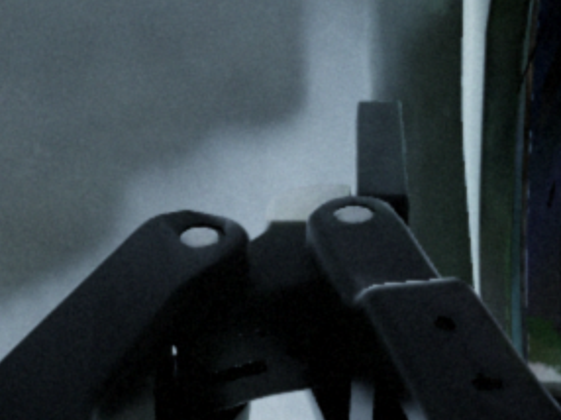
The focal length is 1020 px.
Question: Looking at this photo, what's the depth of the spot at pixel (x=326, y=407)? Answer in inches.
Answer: 5.0 inches

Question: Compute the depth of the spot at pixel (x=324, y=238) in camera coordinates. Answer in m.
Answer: 0.119 meters

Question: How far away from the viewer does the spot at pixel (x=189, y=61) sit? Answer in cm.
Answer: 15.6 centimeters

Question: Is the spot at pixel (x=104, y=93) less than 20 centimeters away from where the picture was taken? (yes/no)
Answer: yes

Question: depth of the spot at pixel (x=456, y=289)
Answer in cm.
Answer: 10.2 centimeters

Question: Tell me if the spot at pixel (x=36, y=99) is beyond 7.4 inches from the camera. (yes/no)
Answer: no

